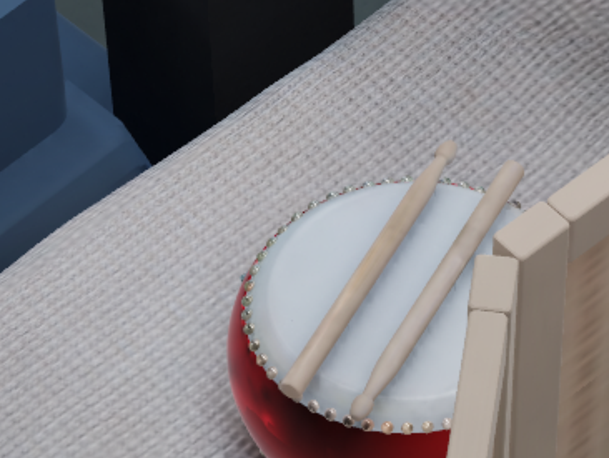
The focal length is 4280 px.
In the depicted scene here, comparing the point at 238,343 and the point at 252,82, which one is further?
the point at 252,82

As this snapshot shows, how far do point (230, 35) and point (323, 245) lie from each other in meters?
0.439

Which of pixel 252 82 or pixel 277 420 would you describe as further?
pixel 252 82

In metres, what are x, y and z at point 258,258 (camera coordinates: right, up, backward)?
(-0.030, -0.020, -2.850)

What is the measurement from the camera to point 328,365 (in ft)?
9.092

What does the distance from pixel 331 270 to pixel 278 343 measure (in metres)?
0.070

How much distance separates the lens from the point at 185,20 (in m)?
3.246

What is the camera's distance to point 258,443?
2.839 meters

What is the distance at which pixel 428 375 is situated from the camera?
2.763 meters

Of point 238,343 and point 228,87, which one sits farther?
point 228,87

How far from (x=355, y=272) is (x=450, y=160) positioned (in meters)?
0.119

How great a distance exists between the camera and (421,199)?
2.842 m

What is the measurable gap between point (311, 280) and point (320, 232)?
0.042 meters

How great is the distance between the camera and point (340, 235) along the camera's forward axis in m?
2.845

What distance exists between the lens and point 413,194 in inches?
111.88

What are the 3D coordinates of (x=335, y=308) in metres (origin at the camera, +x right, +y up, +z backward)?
(0.020, -0.052, -2.780)

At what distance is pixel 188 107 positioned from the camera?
131.09 inches

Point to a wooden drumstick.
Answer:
(313, 352)
